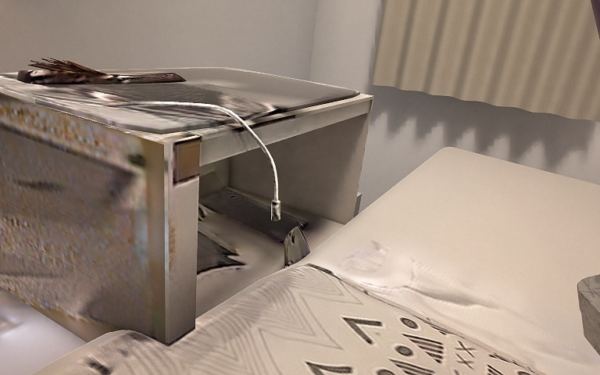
<question>Let me know the depth of the spot at pixel (366, 344). Report lengths in cm. Digits only.</question>
<answer>43.5</answer>
<question>When you look at this picture and think about how far things are from the camera, which would you say is nearer, the spot at pixel (323, 13) or the spot at pixel (1, 91)?</question>
<answer>spot at pixel (1, 91)</answer>
<question>Tell me how far into the scene the spot at pixel (244, 170) sits, measured from the camera. Report lengths in cm. Digits only.</question>
<answer>86.5</answer>
<question>So how far away from us is the spot at pixel (126, 71) in this picture in cm? Digits only.</question>
<answer>59.9</answer>
